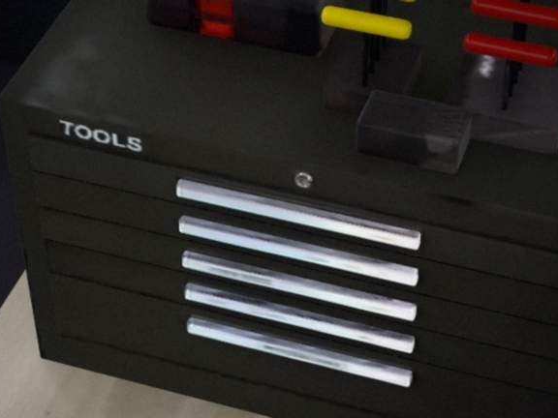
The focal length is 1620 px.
Query: the depth at the red hex key at (510,53)?
Result: The camera is 159 cm from the red hex key at (510,53).
Query: Distance of the chest drawer at (350,289) from the lens?
Result: 174 cm, roughly.
Query: At what distance from the camera does the yellow hex key at (334,16) appear?
Result: Maybe 164 cm.
Query: Range to pixel (103,336)?
Result: 194 cm.
Query: please estimate depth for pixel (536,253)
Result: I'd estimate 162 cm.
Query: Tell me the distance from the camera to the dark grey box at (449,131).
Result: It's 161 cm away.
Query: Where along the depth axis is pixel (69,240), counting from the camera?
Result: It's about 184 cm away.
Query: Estimate how far from the lens pixel (438,275) is.
Result: The depth is 169 cm.
